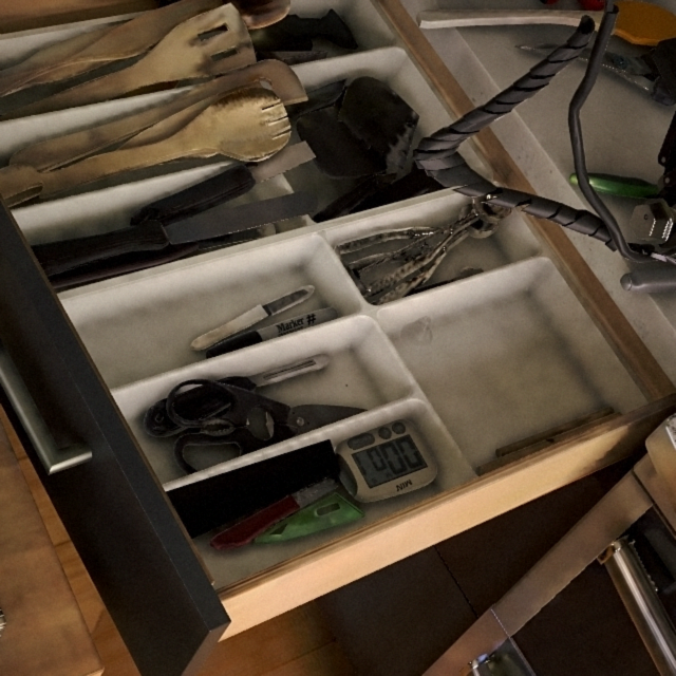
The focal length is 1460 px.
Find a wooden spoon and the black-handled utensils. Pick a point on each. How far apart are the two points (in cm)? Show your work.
Wooden spoon: pixel (245, 131), depth ≈ 135.7 cm
Black-handled utensils: pixel (216, 223), depth ≈ 131.3 cm
Difference in the image plane ≈ 9.2 cm
Depth difference = 135.7 − 131.3 = 4.4 cm
Straight-line distance = √(difference in the image plane² + depth difference²) = √(9.2² + 4.4²) = 10.2 cm
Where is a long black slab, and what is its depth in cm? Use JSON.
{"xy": [259, 491], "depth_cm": 119.4}
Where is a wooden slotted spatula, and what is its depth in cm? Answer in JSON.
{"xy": [179, 53], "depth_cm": 138.6}
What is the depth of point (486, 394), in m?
1.36
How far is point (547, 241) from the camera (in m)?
1.44
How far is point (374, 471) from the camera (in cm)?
124.3
